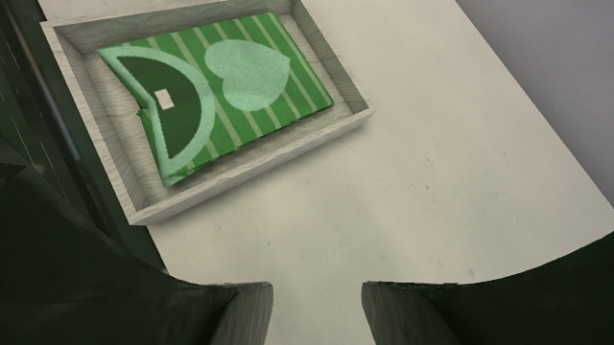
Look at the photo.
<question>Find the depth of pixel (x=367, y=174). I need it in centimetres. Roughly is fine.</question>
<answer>roughly 29 centimeters</answer>
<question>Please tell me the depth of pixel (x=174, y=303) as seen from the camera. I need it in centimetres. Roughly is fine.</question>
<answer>roughly 3 centimeters</answer>
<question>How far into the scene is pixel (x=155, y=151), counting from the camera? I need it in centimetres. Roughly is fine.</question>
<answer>roughly 21 centimeters</answer>
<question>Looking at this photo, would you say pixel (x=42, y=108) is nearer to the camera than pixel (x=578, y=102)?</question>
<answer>yes</answer>
